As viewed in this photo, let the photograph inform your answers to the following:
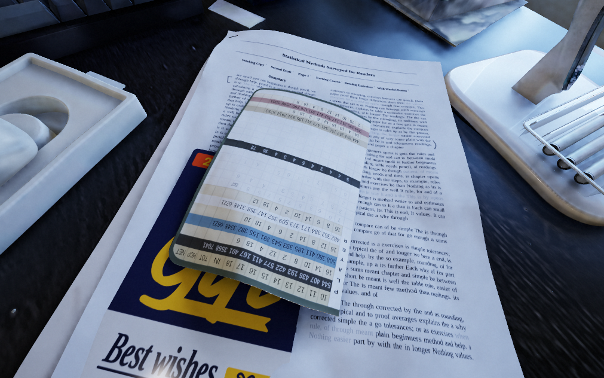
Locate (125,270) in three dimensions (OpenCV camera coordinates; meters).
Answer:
(-0.093, 0.043, 0.127)

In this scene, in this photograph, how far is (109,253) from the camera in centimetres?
13.1

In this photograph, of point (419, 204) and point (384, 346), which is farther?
point (419, 204)

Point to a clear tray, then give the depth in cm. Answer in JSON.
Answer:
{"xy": [536, 122], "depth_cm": 19.3}

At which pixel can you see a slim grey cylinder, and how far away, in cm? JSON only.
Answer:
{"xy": [582, 152], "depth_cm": 18.0}

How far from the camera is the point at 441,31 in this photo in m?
0.27

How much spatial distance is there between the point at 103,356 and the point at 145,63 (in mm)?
215

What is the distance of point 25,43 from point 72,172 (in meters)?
0.13

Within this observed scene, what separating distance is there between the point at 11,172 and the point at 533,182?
1.099ft

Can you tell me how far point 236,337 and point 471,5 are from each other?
412mm

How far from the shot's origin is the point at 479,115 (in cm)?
20.9

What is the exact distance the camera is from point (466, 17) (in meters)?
0.30

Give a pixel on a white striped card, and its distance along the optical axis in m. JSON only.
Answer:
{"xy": [291, 165], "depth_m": 0.159}

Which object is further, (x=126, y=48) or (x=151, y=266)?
(x=126, y=48)

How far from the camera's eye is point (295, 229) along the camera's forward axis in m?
0.14

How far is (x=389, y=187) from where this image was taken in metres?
0.17

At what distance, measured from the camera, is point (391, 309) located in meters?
0.13

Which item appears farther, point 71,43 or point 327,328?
point 71,43

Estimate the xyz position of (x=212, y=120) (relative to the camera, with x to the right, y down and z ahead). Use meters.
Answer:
(-0.067, -0.052, 0.183)

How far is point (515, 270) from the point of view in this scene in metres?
0.15
